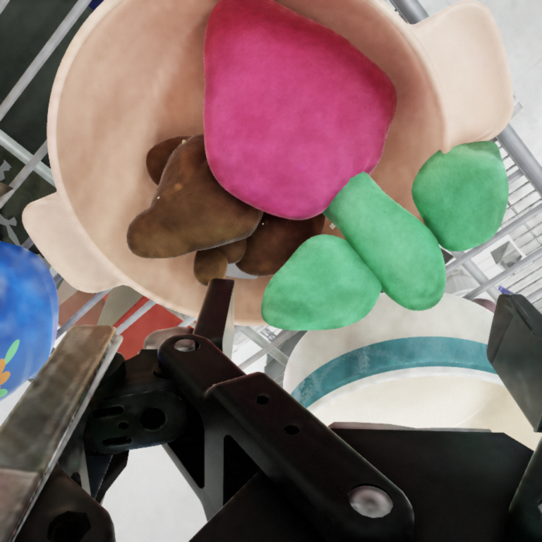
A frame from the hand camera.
Prompt: Looking at this photo, would you say pixel (332,63) is nearer to the camera than pixel (431,480)?
A: No B: Yes
Response: A: No

Prompt: Looking at this photo, would you say pixel (134,119) is nearer to the camera than pixel (251,142)?
A: No B: Yes
Response: A: No

Prompt: Depth to pixel (230,83), please.
A: 11.3 cm B: 16.0 cm
Response: B: 16.0 cm

Prompt: What depth does the camera see pixel (293,90) at?
A: 9.4 cm B: 15.7 cm
Response: B: 15.7 cm

Prompt: Between pixel (134,119) and pixel (293,90), how far is it?
A: 26.0 cm B: 7.2 cm C: 49.6 cm D: 13.7 cm
Response: B: 7.2 cm

Prompt: Find the depth of pixel (366,152).
A: 16.5 cm B: 11.8 cm C: 32.4 cm D: 23.1 cm
Response: A: 16.5 cm

